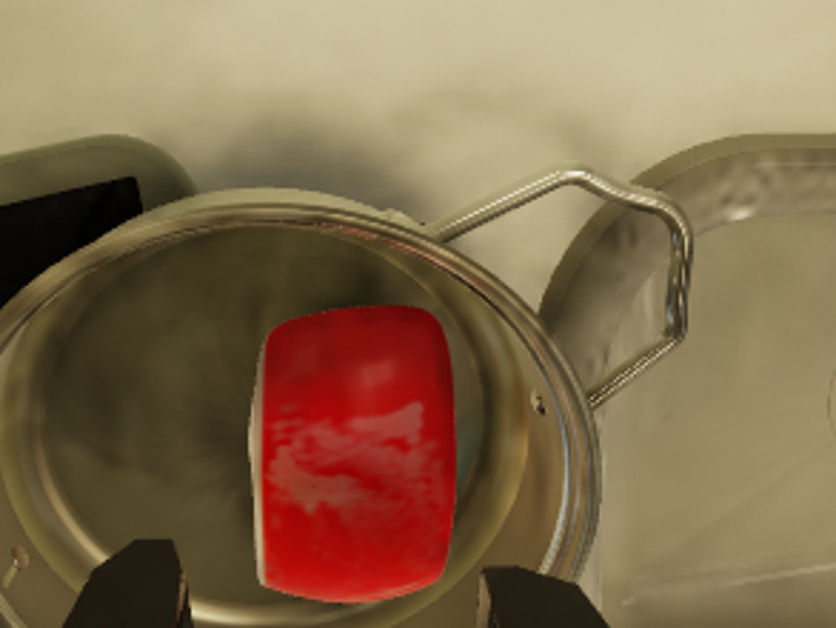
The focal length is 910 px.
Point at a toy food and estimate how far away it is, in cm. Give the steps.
Position in the image: (323, 386)
Endpoints: (251, 453), (455, 453)
Apparent span = 455 - 251 = 204 px
Real span ~ 2.8 cm
Distance = focal length * real span / apparent span = 910 * 2.8 / 204 = 12.5 cm
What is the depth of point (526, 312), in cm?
11.4
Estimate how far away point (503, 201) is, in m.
0.114
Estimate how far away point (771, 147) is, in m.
0.130
